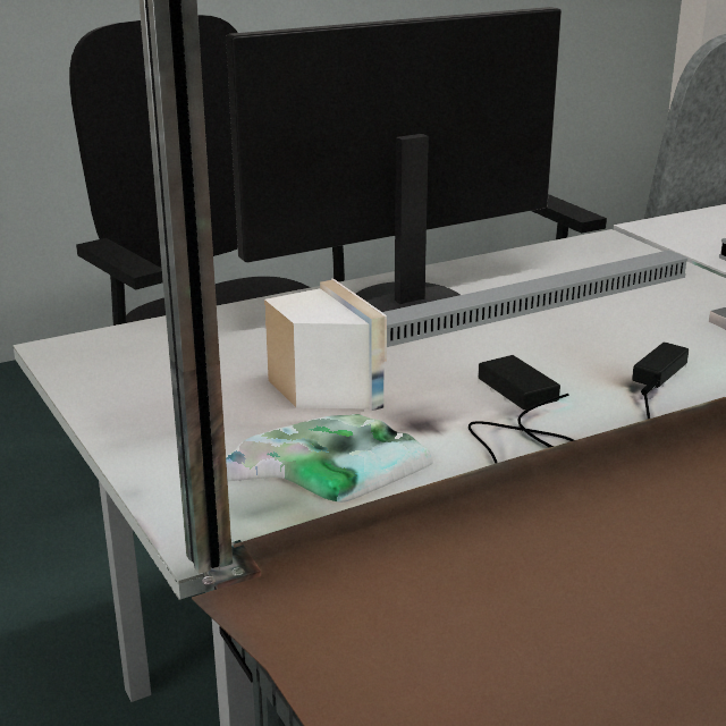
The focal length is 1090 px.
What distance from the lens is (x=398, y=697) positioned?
1.011 meters

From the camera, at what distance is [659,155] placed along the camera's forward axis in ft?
7.615

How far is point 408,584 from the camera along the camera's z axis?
116.5 centimetres

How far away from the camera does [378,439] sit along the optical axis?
1420 mm

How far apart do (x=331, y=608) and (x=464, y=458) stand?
0.366 meters

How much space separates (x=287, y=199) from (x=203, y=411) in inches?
27.37

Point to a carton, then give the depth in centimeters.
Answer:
[339, 346], 151.5 centimeters

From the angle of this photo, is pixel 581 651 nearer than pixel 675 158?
Yes

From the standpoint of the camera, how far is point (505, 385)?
1576mm

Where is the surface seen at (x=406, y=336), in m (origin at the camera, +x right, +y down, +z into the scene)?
(0.071, -0.043, 1.759)

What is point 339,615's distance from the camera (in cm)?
111.9

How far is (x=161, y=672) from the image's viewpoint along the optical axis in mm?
2132

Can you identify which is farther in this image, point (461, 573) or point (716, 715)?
point (461, 573)

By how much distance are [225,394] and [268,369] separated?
0.077m

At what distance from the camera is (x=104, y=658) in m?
2.169

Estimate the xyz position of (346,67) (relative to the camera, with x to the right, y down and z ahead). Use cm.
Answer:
(-2.5, -45.7, 168.1)

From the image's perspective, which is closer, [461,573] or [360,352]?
[461,573]

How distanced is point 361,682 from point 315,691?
1.74 inches
